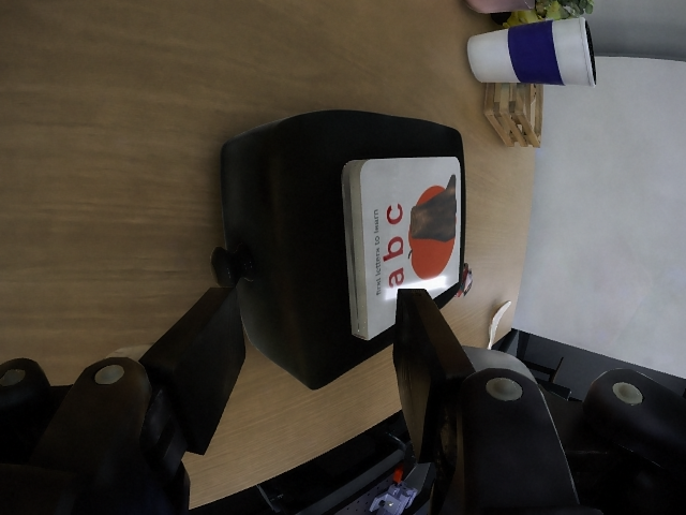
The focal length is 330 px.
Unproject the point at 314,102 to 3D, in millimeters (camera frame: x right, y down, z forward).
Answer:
(-20, -108, 210)

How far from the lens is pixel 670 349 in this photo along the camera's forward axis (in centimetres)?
43.6

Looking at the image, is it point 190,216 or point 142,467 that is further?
point 190,216

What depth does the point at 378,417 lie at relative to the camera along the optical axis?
0.34m

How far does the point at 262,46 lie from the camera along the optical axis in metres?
0.17

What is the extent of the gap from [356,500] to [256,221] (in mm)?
519

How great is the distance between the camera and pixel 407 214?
17.0 cm

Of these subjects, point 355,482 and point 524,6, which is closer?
point 524,6

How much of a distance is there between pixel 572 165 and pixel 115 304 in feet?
2.80

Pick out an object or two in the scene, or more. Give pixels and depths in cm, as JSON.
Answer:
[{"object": "book", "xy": [392, 230], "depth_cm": 16.3}, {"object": "white spoon", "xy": [503, 305], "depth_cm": 51.1}, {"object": "wooden crate", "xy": [503, 98], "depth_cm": 37.3}, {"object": "white tumbler", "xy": [545, 56], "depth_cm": 27.3}]

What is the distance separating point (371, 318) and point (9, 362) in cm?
14.9

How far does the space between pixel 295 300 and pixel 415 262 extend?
0.07 metres

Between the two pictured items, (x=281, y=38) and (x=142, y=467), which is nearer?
(x=142, y=467)

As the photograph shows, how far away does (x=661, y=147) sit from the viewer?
448mm

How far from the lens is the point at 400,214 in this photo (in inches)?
6.53

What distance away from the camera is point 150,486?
30 mm

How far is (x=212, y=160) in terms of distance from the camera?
6.71 inches

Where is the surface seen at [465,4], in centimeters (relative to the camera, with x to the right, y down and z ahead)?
(16.9, -34.7, 33.4)
